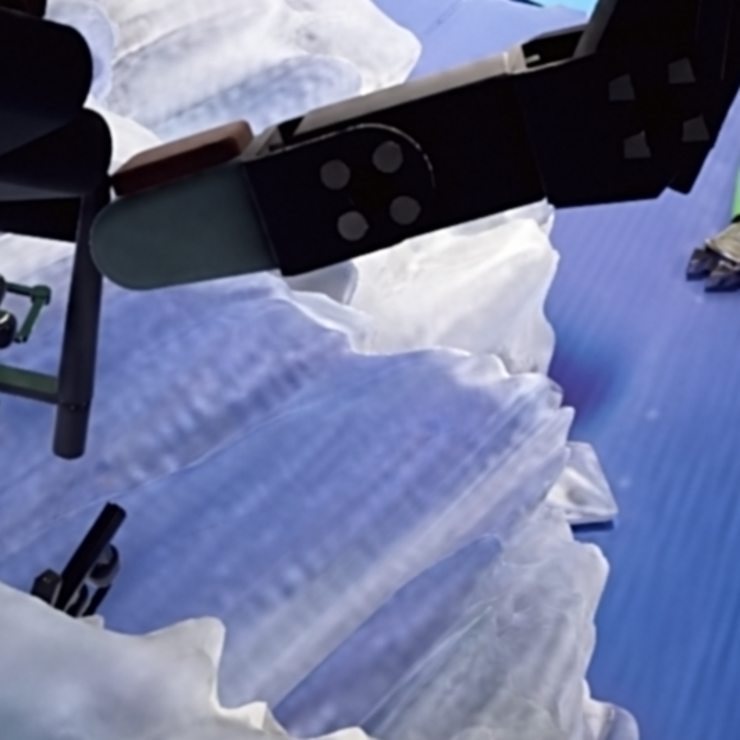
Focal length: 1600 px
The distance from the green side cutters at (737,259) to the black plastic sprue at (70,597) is 25.7 centimetres.
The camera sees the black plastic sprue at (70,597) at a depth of 22.9 centimetres.
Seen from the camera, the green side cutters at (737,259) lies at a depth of 43.4 centimetres.
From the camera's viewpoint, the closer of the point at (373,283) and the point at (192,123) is the point at (373,283).
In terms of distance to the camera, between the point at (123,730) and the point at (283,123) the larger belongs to the point at (283,123).
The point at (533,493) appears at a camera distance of 25.5 centimetres.
